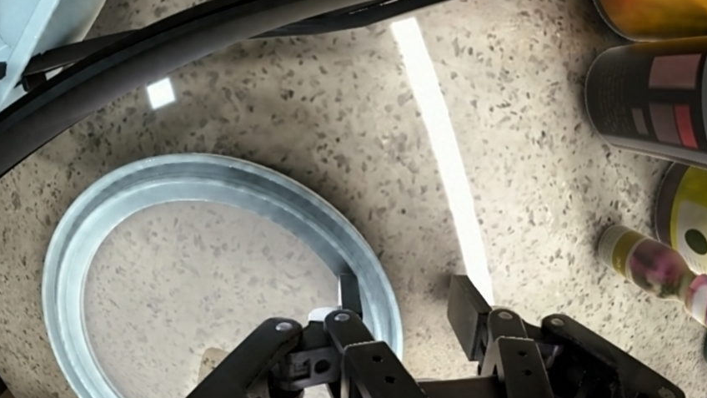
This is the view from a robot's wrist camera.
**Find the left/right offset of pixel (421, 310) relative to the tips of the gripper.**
right: 1.1 cm

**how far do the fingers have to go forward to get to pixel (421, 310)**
0.5 cm

